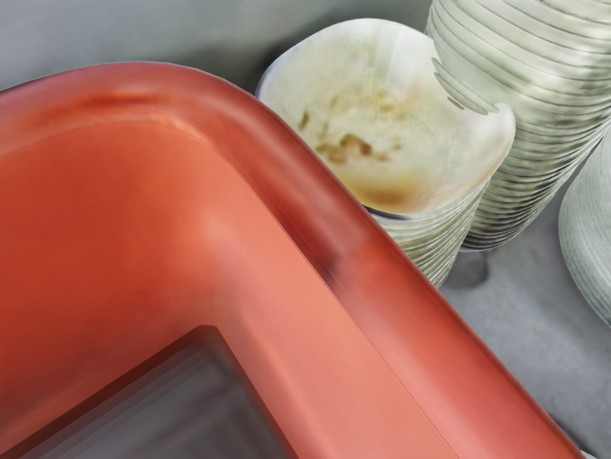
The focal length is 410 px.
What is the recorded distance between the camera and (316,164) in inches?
5.14

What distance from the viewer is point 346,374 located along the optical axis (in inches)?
5.44

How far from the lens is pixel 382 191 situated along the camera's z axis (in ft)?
0.878

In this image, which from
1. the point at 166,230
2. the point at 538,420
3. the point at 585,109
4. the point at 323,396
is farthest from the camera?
the point at 585,109

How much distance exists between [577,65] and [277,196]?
179 mm

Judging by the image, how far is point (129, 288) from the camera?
22.2 cm

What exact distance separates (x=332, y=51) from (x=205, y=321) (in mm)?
203

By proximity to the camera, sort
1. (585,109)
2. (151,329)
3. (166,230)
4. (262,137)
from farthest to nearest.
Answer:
(151,329)
(585,109)
(166,230)
(262,137)

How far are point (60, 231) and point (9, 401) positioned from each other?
124 mm

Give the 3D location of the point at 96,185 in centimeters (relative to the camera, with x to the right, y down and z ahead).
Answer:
(-8.5, -1.8, 16.5)

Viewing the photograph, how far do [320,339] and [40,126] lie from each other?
0.398 feet

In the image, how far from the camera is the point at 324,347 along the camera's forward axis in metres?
0.145

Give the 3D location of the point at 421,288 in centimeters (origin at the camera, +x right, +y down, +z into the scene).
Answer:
(3.2, 1.6, 11.2)

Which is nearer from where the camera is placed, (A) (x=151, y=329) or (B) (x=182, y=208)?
(B) (x=182, y=208)

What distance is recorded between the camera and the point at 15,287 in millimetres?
177

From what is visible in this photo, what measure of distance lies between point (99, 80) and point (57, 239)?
0.072m

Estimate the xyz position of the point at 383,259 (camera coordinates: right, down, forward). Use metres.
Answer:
(0.022, 0.009, 0.115)

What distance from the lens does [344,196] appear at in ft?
0.410

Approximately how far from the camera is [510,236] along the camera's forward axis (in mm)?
358

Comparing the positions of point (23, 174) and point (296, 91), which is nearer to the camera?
point (23, 174)

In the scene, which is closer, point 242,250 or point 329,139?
point 242,250

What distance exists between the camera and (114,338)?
24.4 centimetres

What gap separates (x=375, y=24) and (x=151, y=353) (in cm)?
26.8
